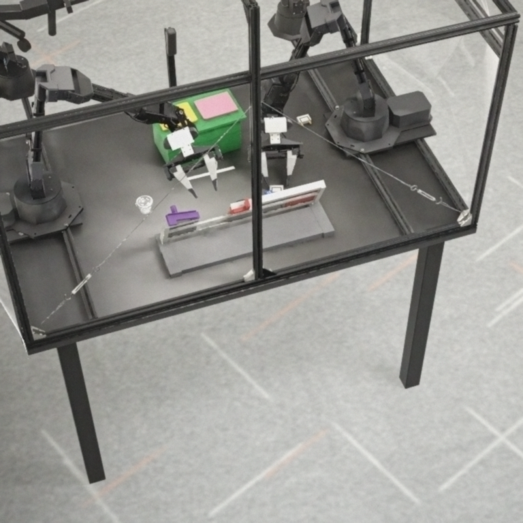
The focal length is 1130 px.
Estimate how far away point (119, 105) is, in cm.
226.1
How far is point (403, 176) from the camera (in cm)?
308.2
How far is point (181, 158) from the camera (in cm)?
281.1
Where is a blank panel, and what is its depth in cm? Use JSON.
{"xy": [220, 100], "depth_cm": 309.3}
